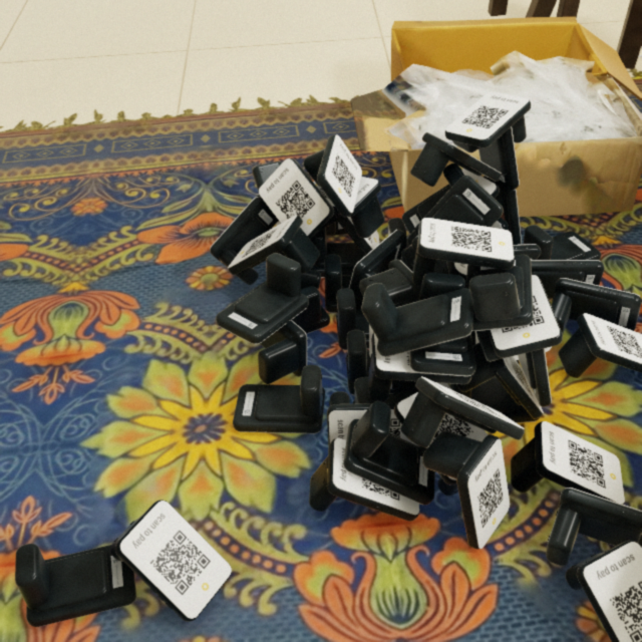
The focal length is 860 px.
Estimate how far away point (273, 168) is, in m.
1.800
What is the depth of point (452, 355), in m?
1.327
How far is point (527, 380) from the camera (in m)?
1.451
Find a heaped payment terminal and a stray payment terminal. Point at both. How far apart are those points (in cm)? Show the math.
Heaped payment terminal: at (597, 474), depth ≈ 130.9 cm
Stray payment terminal: at (110, 587), depth ≈ 122.9 cm
Difference in the image plane ≈ 73.3 cm
Depth difference = 130.9 - 122.9 = 8.0 cm
Total distance = √(difference in the image plane² + depth difference²) = √(73.3² + 8.0²) = 73.7 cm
